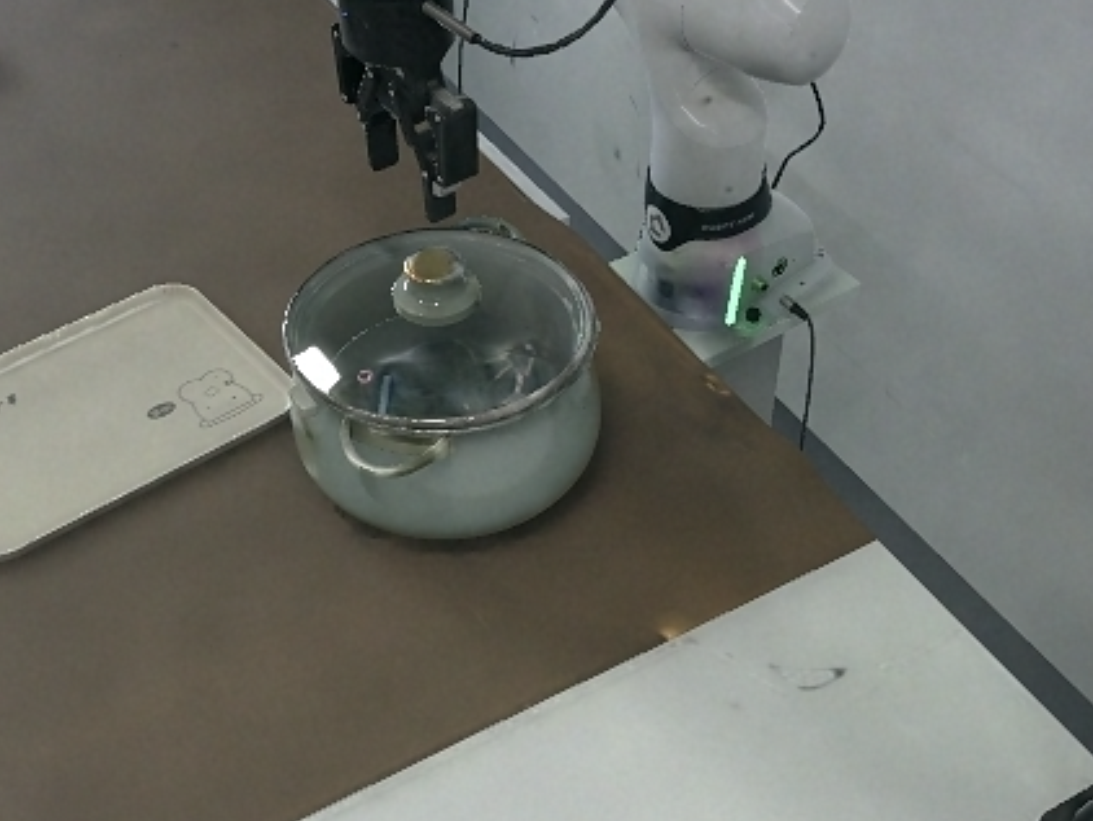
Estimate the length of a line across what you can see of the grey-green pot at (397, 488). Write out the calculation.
Real size ≈ 23.4 cm
Edges: (311, 475), (600, 393)
Size in the image = √((600 - 311)² + (475 - 393)²) = 300 px
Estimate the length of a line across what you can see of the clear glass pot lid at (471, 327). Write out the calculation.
Real size ≈ 23.5 cm
Edges: (282, 327), (590, 327)
Size in the image = 590 - 282 = 308 px
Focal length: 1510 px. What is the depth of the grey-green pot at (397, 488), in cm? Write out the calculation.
Depth = focal length × real size / size in the image = 1510 × 23.4 / 300 = 117.8 cm
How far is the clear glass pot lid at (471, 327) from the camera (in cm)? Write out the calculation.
Depth = focal length × real size / size in the image = 1510 × 23.5 / 308 = 115.2 cm
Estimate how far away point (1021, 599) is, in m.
2.08
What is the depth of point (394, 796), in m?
1.05
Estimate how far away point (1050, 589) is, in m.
2.01
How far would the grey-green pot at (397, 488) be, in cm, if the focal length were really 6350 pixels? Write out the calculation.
Depth = focal length × real size / size in the image = 6350 × 23.4 / 300 = 495.3 cm
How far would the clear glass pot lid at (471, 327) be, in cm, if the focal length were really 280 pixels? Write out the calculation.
Depth = focal length × real size / size in the image = 280 × 23.5 / 308 = 21.4 cm
